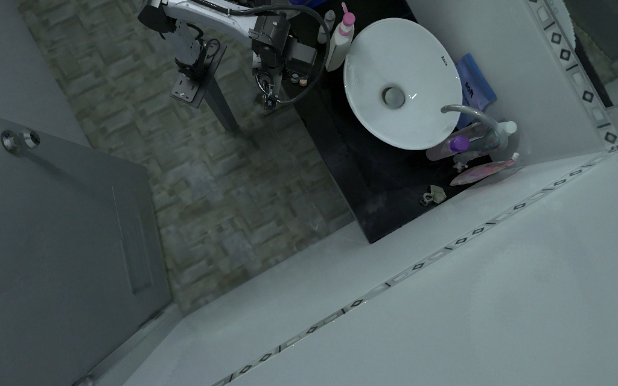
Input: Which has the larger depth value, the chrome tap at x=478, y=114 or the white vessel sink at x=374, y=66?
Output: The white vessel sink.
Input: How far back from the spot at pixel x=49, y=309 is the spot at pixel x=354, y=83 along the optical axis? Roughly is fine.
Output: 0.20 metres.
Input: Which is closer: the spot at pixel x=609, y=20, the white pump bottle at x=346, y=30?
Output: The spot at pixel x=609, y=20.
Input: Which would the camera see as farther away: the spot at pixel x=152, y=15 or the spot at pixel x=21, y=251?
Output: The spot at pixel x=21, y=251.
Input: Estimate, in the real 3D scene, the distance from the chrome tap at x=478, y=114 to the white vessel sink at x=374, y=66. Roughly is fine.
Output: 0.38 metres.
